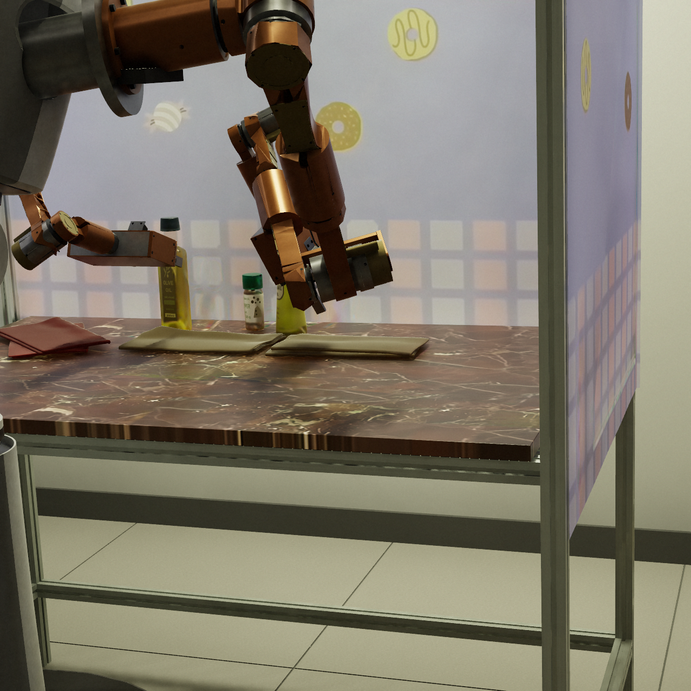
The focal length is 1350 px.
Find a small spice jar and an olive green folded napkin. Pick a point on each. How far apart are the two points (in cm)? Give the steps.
Small spice jar: at (254, 323), depth ≈ 237.6 cm
Olive green folded napkin: at (158, 335), depth ≈ 233.0 cm
Gap in the image plane ≈ 16.5 cm
Depth gap = 237.6 - 233.0 = 4.6 cm
Straight-line distance = √(gap in the image plane² + depth gap²) = √(16.5² + 4.6²) = 17.1 cm
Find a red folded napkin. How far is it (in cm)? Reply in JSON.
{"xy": [41, 333], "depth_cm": 235.8}
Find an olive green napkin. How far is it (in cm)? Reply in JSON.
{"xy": [380, 355], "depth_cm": 211.7}
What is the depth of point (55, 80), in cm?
155.7
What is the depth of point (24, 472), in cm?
271.6
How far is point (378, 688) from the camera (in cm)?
264.9
